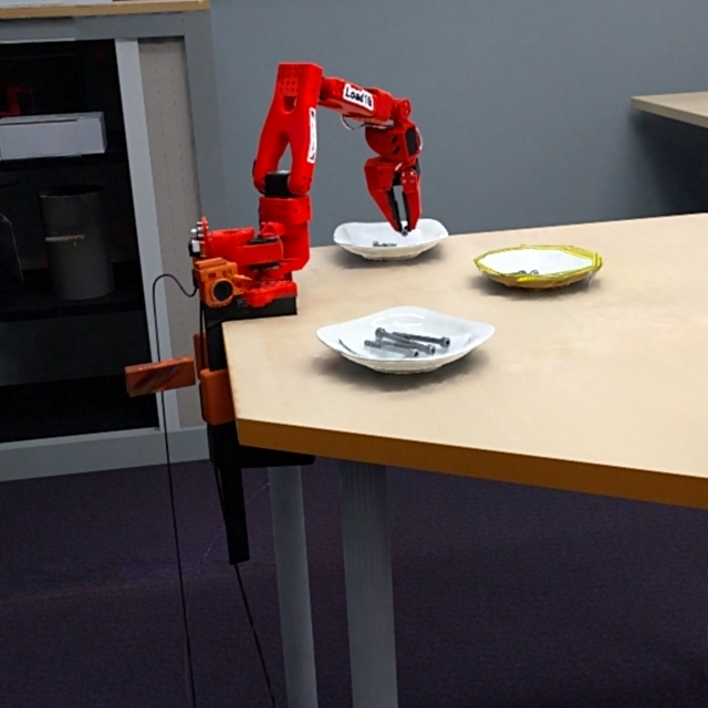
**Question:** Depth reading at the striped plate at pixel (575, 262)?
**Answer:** ~1.30 m

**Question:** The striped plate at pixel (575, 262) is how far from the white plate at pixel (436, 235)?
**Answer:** ~0.23 m

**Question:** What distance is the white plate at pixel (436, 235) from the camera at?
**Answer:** ~1.47 m

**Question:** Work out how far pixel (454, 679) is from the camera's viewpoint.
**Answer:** ~1.80 m

